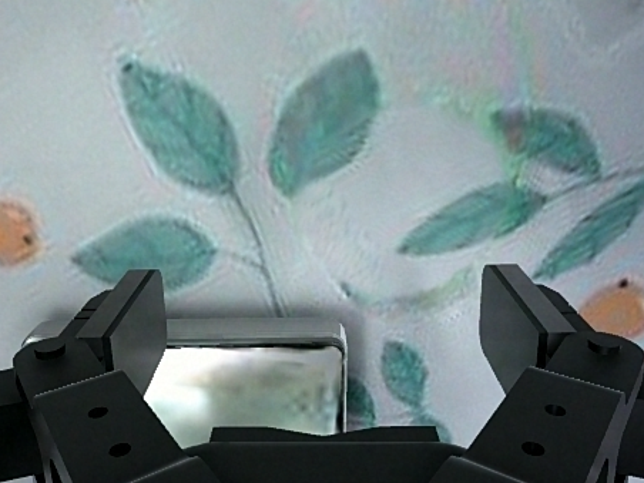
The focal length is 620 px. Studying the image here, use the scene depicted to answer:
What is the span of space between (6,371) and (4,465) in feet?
0.052

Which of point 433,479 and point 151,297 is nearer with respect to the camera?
point 433,479

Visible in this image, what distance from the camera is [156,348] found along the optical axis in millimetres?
142

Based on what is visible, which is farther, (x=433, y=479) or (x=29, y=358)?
(x=29, y=358)

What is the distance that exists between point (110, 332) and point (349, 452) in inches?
2.12

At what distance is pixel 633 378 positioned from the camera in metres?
0.096

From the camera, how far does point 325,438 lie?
8.5cm

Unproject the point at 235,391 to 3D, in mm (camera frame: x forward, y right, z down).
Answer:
(189, -26, 45)

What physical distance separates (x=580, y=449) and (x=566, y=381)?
0.048 ft

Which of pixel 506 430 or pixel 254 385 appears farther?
pixel 254 385

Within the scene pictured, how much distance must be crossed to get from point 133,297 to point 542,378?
81mm

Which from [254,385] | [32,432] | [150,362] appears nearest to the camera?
[32,432]

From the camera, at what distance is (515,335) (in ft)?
0.411

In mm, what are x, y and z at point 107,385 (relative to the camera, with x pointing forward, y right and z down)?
(85, -30, 20)

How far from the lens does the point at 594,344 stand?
103 millimetres

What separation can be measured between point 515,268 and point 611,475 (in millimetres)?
59

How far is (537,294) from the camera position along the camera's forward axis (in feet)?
0.418

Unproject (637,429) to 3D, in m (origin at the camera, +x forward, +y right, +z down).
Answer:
(0.101, 0.049, 0.029)

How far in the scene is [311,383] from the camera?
0.618ft

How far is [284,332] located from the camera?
0.618 feet

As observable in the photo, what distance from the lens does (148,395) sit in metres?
0.189

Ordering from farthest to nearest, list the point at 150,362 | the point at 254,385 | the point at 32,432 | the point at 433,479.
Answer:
the point at 254,385
the point at 150,362
the point at 32,432
the point at 433,479

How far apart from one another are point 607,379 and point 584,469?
1.18 inches
